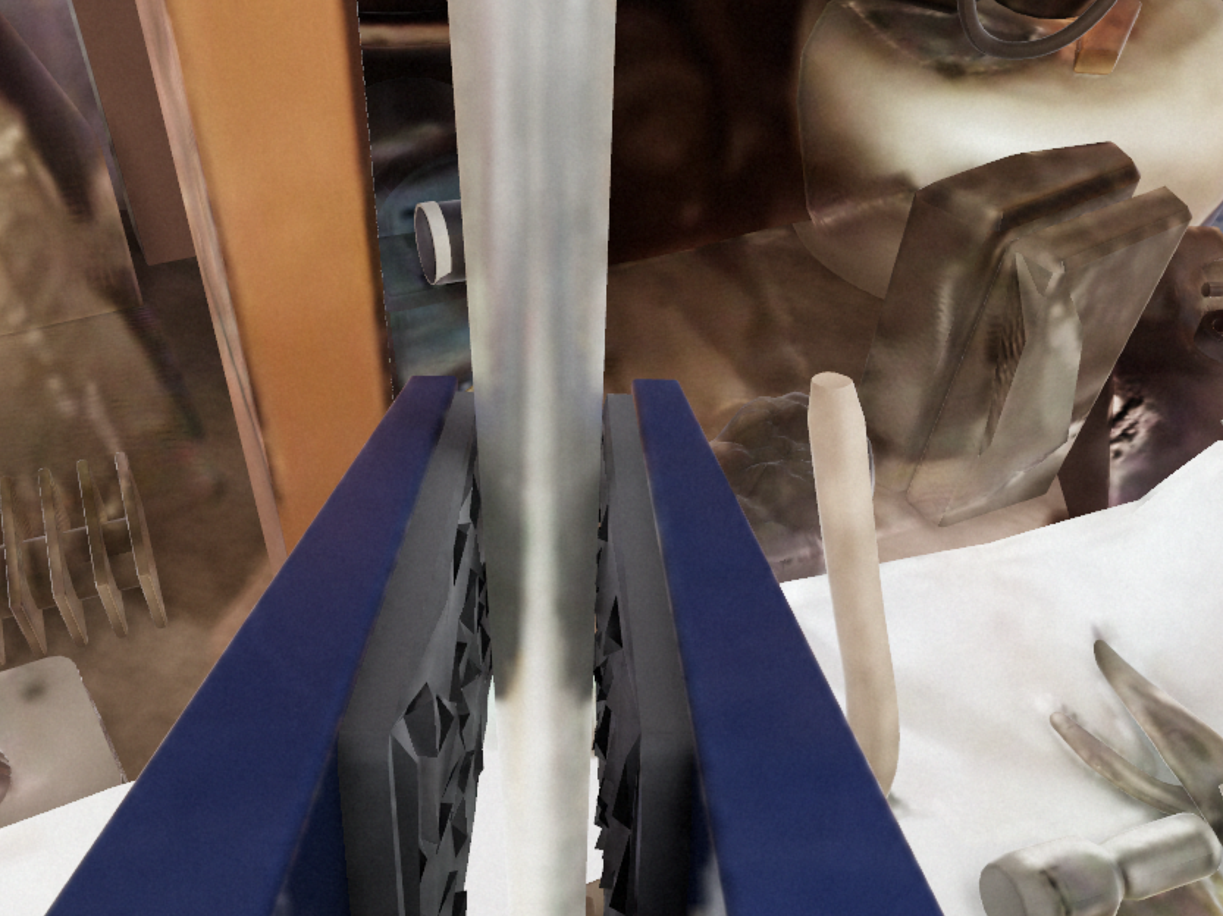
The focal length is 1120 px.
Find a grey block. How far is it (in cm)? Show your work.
Position in the image: (1009, 314)
Edges: (903, 490), (1086, 144)
Size in pixels = √((1086 − 903)² + (490 − 144)²) = 391 px
Actual size ≈ 19.9 cm
Distance = focal length × actual size ÷ size in pixels = 1120 × 19.9 ÷ 391 = 57.0 cm
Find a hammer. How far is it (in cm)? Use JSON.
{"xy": [1050, 887], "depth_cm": 35.7}
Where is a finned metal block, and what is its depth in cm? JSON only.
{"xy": [121, 555], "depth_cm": 56.1}
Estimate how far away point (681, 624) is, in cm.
5.0
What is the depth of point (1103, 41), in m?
0.671
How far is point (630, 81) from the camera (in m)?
0.691
